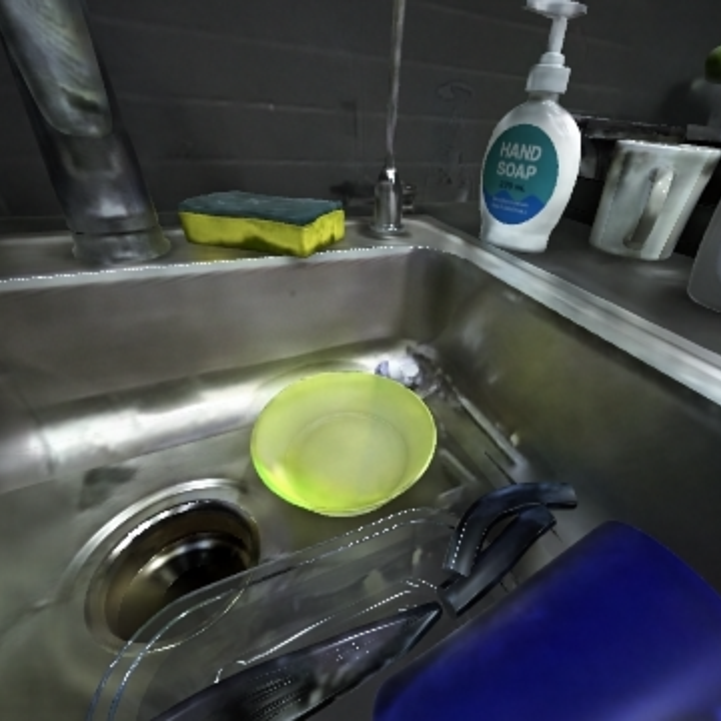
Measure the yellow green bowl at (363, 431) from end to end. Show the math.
Physical size ≈ 12.3 cm
Opposite edges: (250, 443), (436, 443)
Size in pixels = 436 - 250 = 186 px
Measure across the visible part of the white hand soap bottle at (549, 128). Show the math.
Physical size ≈ 6.0 cm
Opposite edges: (504, 117), (580, 136)
Size in pixels = √((580 - 504)² + (136 - 117)²) = 78 px
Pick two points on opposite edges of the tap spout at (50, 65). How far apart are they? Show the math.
Physical size ≈ 3.8 cm
Opposite edges: (24, 78), (92, 45)
Size in pixels = √((92 - 24)² + (78 - 45)²) = 76 px
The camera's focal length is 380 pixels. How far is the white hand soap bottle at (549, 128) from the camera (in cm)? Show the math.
Depth = focal length × physical size / size in pixels = 380 × 6.0 / 78 = 29.2 cm
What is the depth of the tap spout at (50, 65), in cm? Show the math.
Depth = focal length × physical size / size in pixels = 380 × 3.8 / 76 = 19.0 cm
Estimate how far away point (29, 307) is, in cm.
22.9
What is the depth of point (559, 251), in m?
0.35
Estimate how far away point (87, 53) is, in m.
0.19
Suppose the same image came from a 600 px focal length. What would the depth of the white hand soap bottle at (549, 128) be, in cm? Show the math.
Depth = focal length × physical size / size in pixels = 600 × 6.0 / 78 = 46.2 cm
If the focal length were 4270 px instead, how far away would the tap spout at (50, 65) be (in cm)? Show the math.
Depth = focal length × physical size / size in pixels = 4270 × 3.8 / 76 = 213.5 cm
